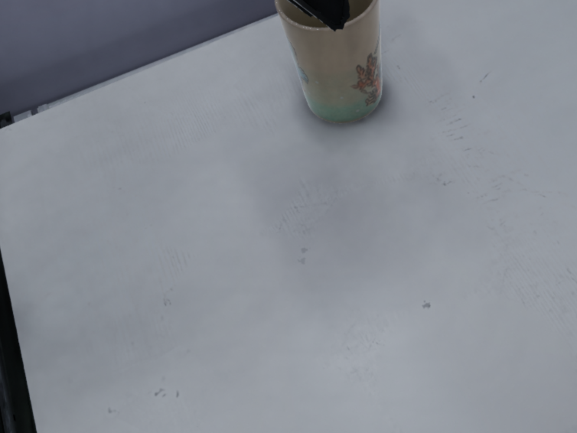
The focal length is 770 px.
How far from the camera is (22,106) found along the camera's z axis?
89.5 centimetres

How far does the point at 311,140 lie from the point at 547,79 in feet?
0.793

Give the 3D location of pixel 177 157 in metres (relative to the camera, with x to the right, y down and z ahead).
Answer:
(-0.112, -0.060, 0.783)

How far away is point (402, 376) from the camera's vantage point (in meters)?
0.623

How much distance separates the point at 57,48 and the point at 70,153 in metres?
0.126

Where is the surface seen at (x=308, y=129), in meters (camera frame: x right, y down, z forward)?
(0.020, -0.088, 0.773)

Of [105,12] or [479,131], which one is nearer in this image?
[479,131]

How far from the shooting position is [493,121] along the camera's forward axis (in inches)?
29.15

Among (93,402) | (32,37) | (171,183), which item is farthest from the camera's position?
(32,37)

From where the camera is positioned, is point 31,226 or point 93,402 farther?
point 31,226

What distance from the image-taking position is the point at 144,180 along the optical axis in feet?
2.542

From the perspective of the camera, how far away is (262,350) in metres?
0.656

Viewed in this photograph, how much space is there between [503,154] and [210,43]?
0.352 metres

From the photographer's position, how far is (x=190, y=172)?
30.31 inches

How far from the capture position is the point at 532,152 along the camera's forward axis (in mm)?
714

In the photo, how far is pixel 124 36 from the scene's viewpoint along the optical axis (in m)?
0.865

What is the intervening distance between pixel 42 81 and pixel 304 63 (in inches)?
13.45

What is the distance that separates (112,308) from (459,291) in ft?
1.023

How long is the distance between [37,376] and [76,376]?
0.036 meters

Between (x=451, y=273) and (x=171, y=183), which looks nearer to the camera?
(x=451, y=273)

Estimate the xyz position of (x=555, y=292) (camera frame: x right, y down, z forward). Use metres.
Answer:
(0.225, 0.064, 0.638)

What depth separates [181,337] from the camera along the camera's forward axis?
2.217 feet

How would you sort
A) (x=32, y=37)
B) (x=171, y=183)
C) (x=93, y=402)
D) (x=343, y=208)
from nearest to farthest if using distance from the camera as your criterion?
(x=93, y=402)
(x=343, y=208)
(x=171, y=183)
(x=32, y=37)
